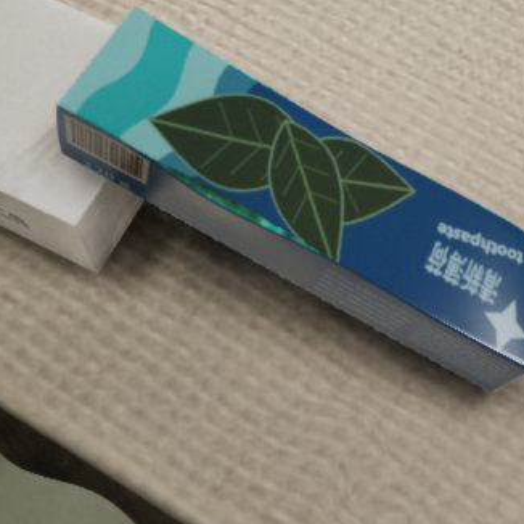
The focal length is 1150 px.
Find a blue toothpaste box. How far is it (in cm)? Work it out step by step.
Pixel: (446, 277)
Edge pixels: (275, 271), (352, 136)
Size in pixels = sqrt((352 - 275)^2 + (271 - 136)^2) = 155 px
Physical size: about 6.3 cm
Depth = focal length * physical size / size in pixels = 1150 * 6.3 / 155 = 46.7 cm
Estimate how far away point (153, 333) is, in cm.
48.1
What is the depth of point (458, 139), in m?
0.535
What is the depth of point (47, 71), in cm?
49.7
